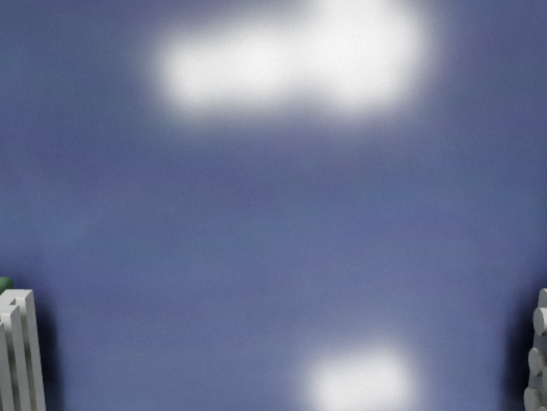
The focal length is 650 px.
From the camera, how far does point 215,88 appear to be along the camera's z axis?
2.98 inches

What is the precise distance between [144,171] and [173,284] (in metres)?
0.01

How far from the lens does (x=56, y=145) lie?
0.254 ft

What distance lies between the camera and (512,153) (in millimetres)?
78

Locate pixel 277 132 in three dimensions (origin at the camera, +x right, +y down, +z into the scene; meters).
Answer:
(0.000, -0.009, 0.077)

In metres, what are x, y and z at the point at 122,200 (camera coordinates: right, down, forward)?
(-0.019, -0.001, 0.079)

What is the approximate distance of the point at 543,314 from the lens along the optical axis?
0.07 meters

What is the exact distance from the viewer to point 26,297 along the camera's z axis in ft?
0.24

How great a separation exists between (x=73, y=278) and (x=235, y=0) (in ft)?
0.13

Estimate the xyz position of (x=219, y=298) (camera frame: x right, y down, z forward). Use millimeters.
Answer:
(-7, 12, 83)

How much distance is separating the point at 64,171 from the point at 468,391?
2.35 inches

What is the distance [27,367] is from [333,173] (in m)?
0.04

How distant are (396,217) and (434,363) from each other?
2.1 cm

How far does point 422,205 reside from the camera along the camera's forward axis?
80 millimetres

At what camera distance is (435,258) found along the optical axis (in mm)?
82

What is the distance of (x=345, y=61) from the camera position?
7.5 centimetres

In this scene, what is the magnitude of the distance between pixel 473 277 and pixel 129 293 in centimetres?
4.4

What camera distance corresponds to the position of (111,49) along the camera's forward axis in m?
0.07
